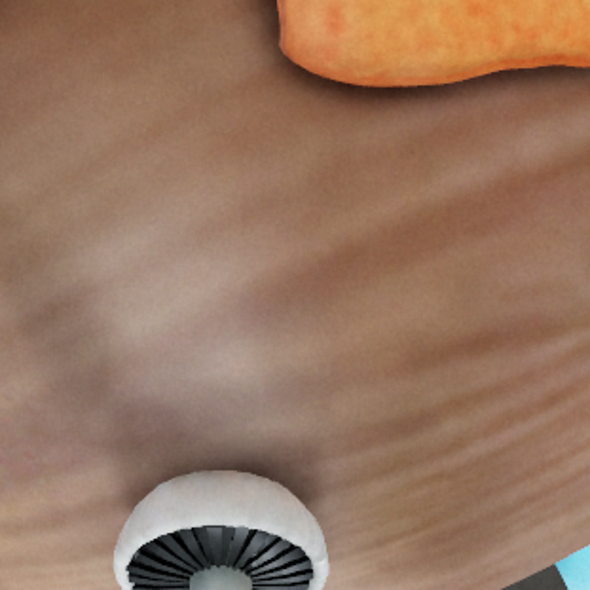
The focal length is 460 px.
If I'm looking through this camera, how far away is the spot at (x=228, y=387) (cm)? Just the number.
8.5
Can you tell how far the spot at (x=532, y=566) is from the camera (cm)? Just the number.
12.7
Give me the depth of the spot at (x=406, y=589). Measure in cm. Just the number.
12.0
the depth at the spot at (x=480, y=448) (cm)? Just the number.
9.9
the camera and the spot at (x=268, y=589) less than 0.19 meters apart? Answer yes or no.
yes
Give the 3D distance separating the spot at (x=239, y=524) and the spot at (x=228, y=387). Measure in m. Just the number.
0.026
